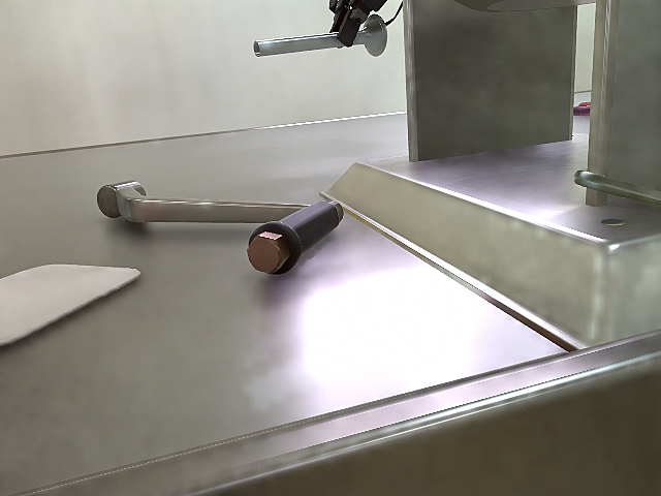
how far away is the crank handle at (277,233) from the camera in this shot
23.7 cm
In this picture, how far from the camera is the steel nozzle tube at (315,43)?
62.8 cm
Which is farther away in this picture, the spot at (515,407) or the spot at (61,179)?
the spot at (61,179)
